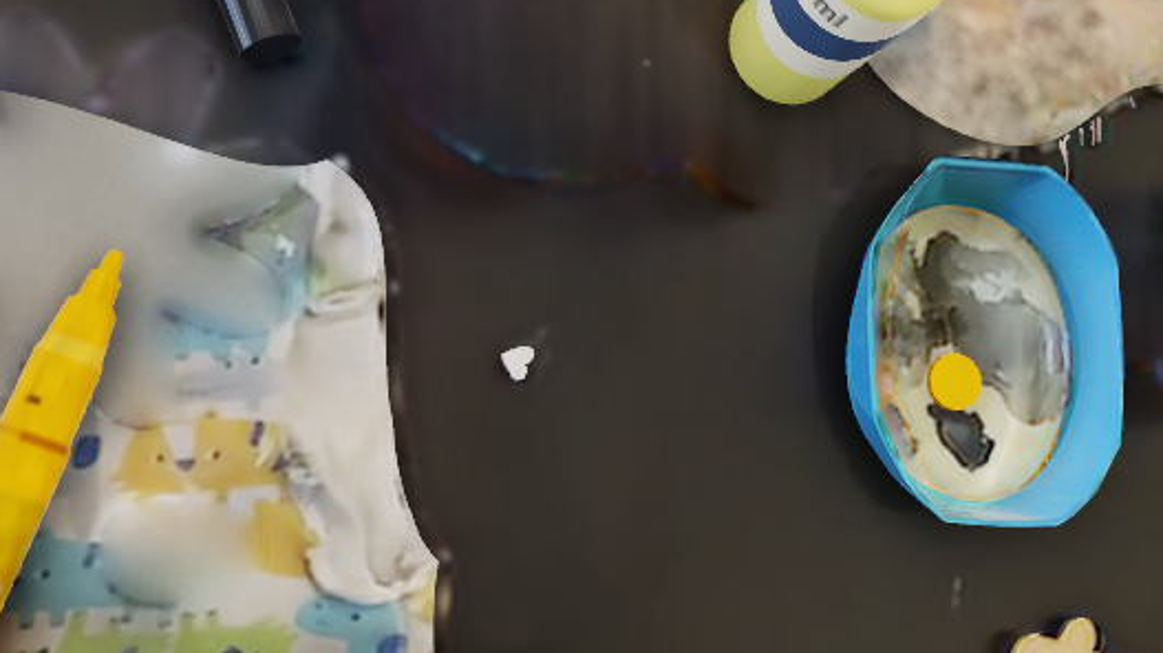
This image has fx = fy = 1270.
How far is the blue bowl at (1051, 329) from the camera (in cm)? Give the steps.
Real size ≈ 10.4 cm
Edge pixels: (978, 524), (995, 159)
Apparent size = √((995 - 978)² + (524 - 159)²) = 365 px
Depth = focal length × real size / apparent size = 1270 × 10.4 / 365 = 36.2 cm
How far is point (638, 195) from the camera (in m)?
0.349
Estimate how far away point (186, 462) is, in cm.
30.4
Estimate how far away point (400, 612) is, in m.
0.316
